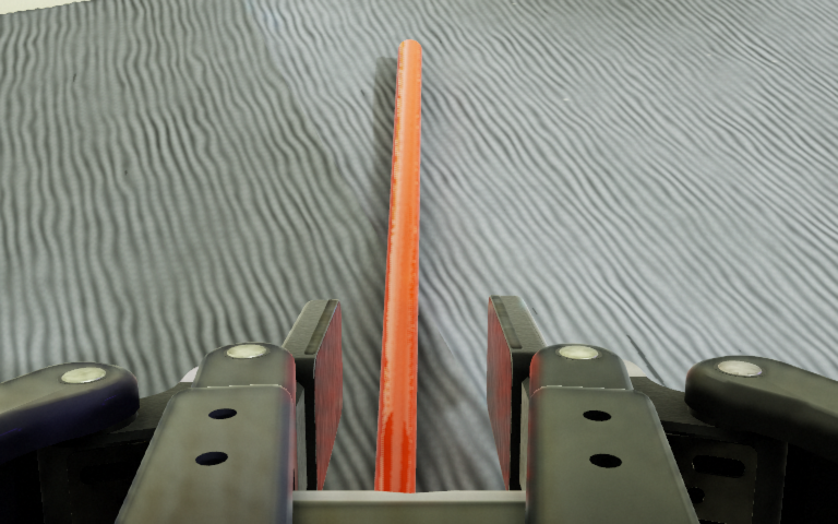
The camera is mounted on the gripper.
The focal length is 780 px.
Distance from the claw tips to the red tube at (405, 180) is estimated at 6 centimeters.
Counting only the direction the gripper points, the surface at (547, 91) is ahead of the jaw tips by 11 centimeters.
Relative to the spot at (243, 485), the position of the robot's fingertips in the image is higher.
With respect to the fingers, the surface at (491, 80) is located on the right.
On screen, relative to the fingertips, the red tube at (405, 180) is higher.
